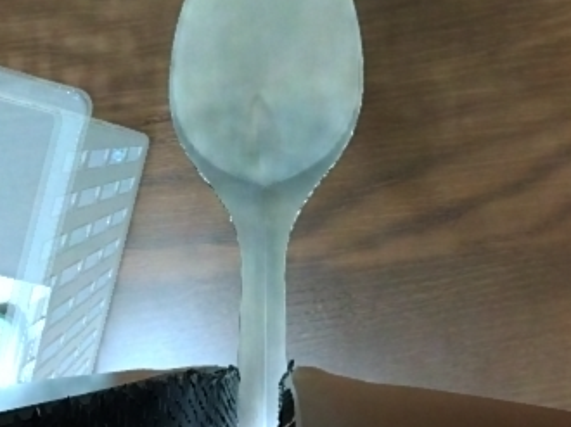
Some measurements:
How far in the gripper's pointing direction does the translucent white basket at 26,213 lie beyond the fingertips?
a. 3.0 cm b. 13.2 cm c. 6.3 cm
b
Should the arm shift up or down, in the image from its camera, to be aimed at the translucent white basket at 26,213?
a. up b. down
a
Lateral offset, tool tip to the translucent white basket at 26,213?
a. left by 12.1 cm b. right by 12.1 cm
a
